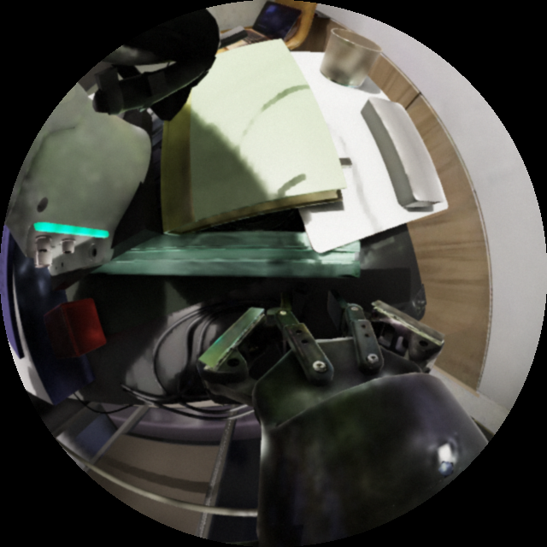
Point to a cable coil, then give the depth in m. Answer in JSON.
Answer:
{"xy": [232, 302], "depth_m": 0.193}

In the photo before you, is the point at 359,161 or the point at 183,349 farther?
the point at 183,349

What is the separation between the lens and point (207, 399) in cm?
20.9

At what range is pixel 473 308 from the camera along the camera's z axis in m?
0.32

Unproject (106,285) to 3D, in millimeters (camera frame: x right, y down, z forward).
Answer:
(-234, 17, 191)

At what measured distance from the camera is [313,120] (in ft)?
0.34

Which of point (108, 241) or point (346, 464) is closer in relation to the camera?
point (346, 464)

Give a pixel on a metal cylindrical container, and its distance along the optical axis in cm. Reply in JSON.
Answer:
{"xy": [344, 76], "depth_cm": 12.6}

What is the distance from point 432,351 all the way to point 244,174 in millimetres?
159

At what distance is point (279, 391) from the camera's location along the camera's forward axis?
0.217ft

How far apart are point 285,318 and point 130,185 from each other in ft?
0.55

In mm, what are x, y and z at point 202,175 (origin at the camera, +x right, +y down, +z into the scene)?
(-52, -72, 120)

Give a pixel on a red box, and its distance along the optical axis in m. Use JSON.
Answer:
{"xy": [85, 331], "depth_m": 0.156}

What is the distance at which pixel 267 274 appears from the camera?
15.4 cm

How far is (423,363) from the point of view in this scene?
0.07 metres

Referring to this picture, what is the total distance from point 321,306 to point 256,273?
0.10m

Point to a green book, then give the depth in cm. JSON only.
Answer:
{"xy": [267, 110], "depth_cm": 10.7}

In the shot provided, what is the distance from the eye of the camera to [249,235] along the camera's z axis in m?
0.15

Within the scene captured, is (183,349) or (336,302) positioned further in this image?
(183,349)

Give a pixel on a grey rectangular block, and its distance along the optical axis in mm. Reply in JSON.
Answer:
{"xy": [402, 163], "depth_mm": 121}

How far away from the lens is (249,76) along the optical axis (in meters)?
0.10

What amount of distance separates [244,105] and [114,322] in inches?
11.72
